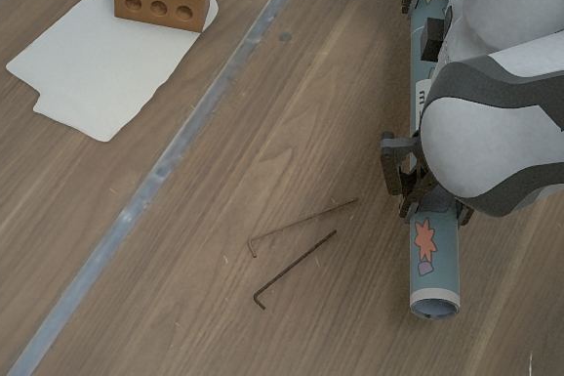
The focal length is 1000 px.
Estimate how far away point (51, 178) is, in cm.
99.6
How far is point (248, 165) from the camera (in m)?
1.029
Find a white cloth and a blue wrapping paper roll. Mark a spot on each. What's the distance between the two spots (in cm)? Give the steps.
White cloth: pixel (76, 78), depth ≈ 106.8 cm
Blue wrapping paper roll: pixel (432, 229), depth ≈ 87.7 cm
Offset across the image ≈ 37.6 cm
Depth offset = 106.8 − 87.7 = 19.1 cm
Distance = √(offset across the image² + depth offset²) = √(37.6² + 19.1²) = 42.2 cm
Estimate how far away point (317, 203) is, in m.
1.010
